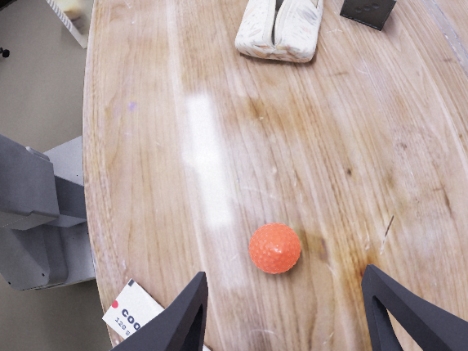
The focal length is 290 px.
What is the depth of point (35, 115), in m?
1.222
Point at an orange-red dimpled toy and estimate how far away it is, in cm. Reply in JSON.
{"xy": [273, 246], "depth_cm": 18.8}
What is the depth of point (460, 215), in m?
0.244
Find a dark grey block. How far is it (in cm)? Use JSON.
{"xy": [369, 5], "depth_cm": 27.4}
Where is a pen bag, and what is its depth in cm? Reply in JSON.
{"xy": [297, 16], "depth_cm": 27.4}
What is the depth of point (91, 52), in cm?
29.4
